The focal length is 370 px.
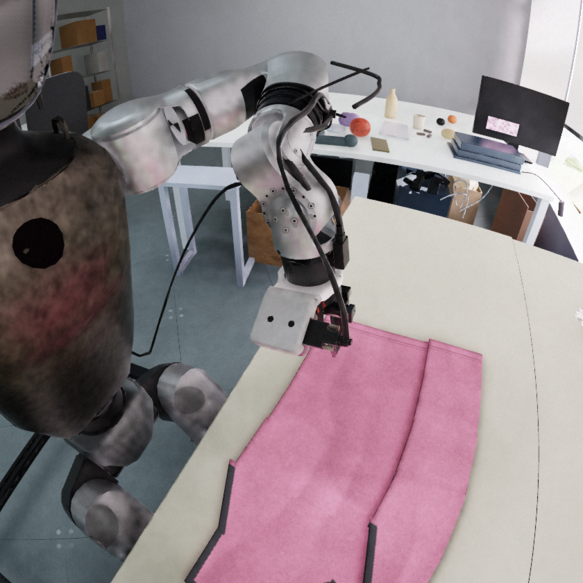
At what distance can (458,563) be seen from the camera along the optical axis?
10.69 inches

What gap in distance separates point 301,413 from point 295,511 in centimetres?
11.9

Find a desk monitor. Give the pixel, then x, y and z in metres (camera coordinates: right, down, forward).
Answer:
[509,101], at (1.181, -1.041, 1.587)

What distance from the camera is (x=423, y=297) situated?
58.8 cm

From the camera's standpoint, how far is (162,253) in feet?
6.794

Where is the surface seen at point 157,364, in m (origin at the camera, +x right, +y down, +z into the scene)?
(-0.554, 0.298, 1.441)

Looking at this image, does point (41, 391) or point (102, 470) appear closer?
point (41, 391)

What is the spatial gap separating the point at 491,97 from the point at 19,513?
2818mm

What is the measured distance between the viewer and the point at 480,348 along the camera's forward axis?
0.501 metres

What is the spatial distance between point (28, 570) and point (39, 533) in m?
0.146

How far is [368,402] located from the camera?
0.425 metres

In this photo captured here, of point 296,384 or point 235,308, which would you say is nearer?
point 296,384

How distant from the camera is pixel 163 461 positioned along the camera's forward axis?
3.640ft

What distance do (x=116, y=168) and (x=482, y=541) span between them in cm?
50.4

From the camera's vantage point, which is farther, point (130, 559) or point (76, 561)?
point (76, 561)

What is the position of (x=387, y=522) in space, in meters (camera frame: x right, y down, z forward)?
(0.097, 0.226, 0.306)

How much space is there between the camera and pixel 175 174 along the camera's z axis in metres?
1.629

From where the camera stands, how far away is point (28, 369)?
23.0 centimetres

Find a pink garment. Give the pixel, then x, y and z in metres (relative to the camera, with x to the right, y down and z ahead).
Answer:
(345, 470), at (0.058, 0.189, 0.357)
